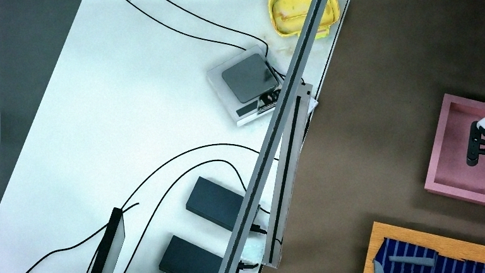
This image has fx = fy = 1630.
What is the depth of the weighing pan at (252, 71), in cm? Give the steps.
True size ≈ 12.4 cm
Edge pixels: (231, 89), (268, 68)
Size in pixels = √((268 - 231)² + (89 - 68)²) = 43 px
Depth = focal length · true size / size in pixels = 1630 · 12.4 / 43 = 470.0 cm
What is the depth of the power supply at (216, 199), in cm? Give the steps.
True size ≈ 9.9 cm
Edge pixels: (208, 219), (223, 187)
Size in pixels = √((223 - 208)² + (219 - 187)²) = 35 px
Depth = focal length · true size / size in pixels = 1630 · 9.9 / 35 = 461.1 cm
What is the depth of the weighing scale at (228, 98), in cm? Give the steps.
True size ≈ 19.3 cm
Edge pixels: (230, 58), (264, 114)
Size in pixels = √((264 - 230)² + (114 - 58)²) = 66 px
Depth = focal length · true size / size in pixels = 1630 · 19.3 / 66 = 476.7 cm
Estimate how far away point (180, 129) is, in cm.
460.0
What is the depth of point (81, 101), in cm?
462.1
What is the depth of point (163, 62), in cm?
467.3
